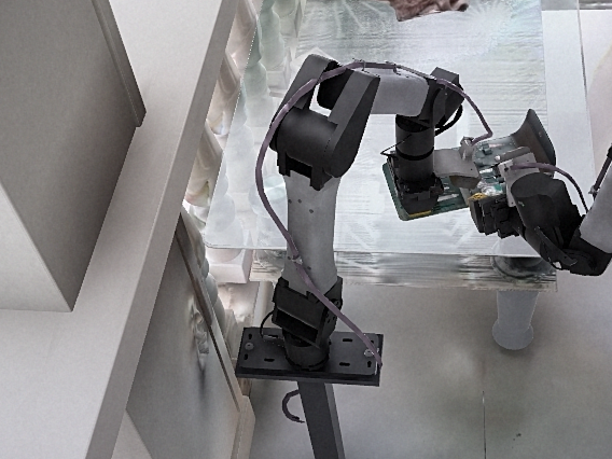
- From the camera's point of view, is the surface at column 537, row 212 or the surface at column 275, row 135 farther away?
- The surface at column 537, row 212
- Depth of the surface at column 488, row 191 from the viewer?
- 1.45 meters
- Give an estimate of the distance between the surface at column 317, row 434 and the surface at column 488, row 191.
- 0.48 meters
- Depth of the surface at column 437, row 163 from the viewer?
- 1.37 meters
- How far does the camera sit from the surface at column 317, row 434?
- 1.47 meters
